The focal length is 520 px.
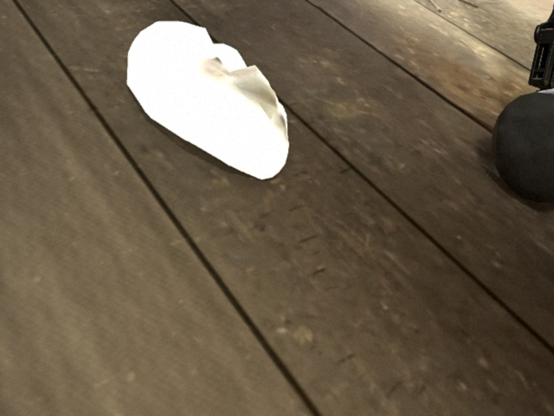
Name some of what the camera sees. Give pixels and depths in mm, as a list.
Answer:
- white rag (168,73): 427 mm

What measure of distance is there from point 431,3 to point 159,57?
0.43 m

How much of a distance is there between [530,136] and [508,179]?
0.04 m

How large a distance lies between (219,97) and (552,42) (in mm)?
302

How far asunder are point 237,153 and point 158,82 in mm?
99

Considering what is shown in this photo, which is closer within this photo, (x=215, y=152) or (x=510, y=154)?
(x=215, y=152)

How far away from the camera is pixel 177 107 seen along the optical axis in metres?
0.41

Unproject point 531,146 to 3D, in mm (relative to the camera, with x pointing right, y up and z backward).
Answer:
(196, 47, -401)

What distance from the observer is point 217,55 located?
0.45 meters

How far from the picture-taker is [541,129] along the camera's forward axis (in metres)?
0.39

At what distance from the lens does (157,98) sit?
41.7cm

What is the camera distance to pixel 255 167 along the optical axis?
1.279ft

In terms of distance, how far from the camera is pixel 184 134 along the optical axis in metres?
0.39

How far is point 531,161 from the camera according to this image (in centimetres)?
40.3

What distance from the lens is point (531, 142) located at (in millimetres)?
400

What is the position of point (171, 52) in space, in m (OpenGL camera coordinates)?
(-0.089, 0.131, -0.440)

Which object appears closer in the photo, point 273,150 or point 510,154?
point 273,150
